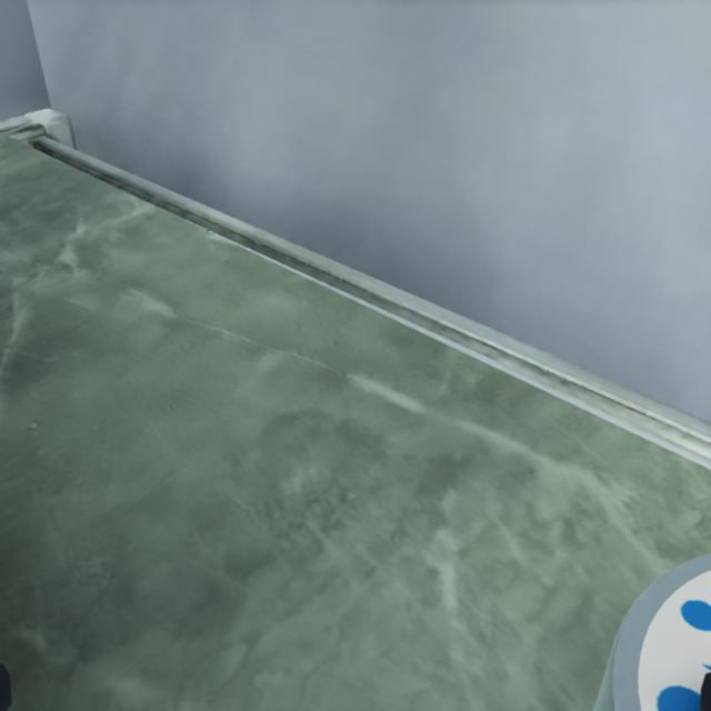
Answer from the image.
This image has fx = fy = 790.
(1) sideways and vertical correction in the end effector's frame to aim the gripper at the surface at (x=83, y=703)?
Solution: Left: 6.2 centimetres and down: 4.4 centimetres
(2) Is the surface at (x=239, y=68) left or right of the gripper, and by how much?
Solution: Left: 6.7 centimetres
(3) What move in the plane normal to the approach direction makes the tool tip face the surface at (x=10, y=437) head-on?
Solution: Left: 11.3 centimetres and up: 0.0 centimetres
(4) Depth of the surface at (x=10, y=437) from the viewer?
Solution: 25.1 centimetres
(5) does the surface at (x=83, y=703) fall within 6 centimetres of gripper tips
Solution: No
